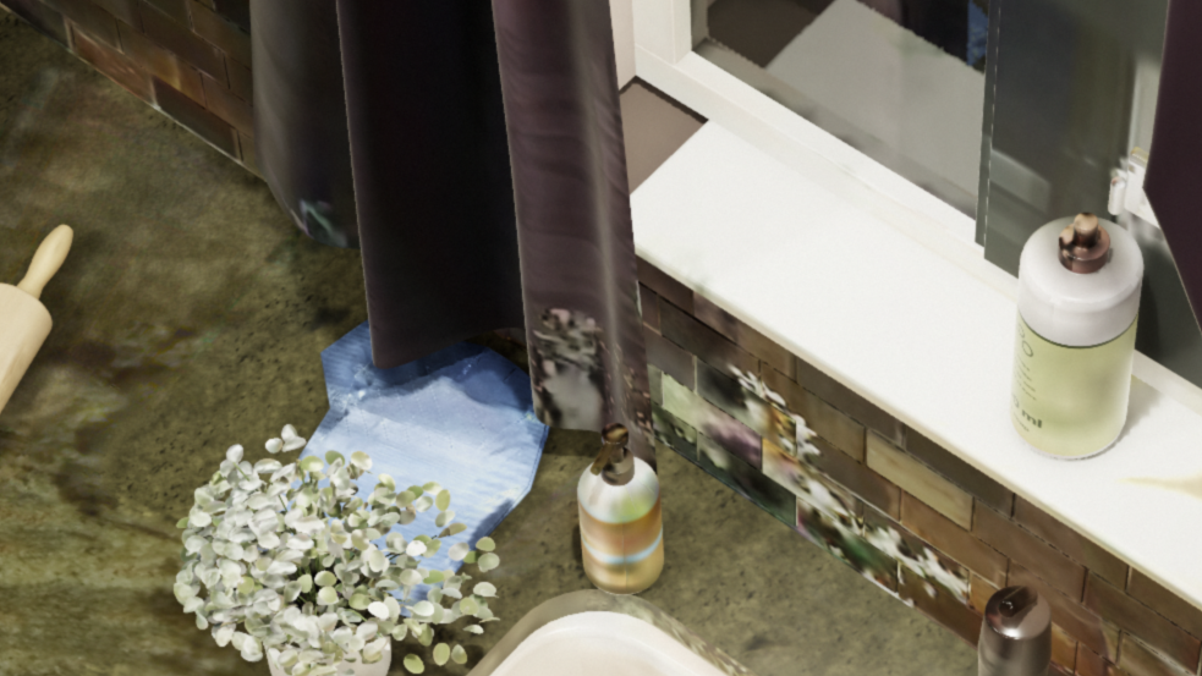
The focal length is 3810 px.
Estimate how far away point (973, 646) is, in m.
2.90
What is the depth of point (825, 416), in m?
2.82
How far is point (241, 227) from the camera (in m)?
3.18
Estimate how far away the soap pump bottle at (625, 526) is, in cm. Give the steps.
True size ≈ 6.1 cm
Edges: (581, 530), (661, 523)
Size in the image = √((661 - 581)² + (530 - 523)²) = 80 px
Depth = focal length · true size / size in the image = 3810 · 6.1 / 80 = 290.5 cm
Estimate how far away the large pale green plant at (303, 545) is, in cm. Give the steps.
True size ≈ 20.3 cm
Edges: (211, 477), (431, 640)
Size in the image = √((431 - 211)² + (640 - 477)²) = 274 px
Depth = focal length · true size / size in the image = 3810 · 20.3 / 274 = 282.3 cm
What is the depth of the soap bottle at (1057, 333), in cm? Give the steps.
True size ≈ 8.1 cm
Edges: (1014, 329), (1134, 341)
Size in the image = √((1134 - 1014)² + (341 - 329)²) = 121 px
Depth = focal length · true size / size in the image = 3810 · 8.1 / 121 = 255.0 cm
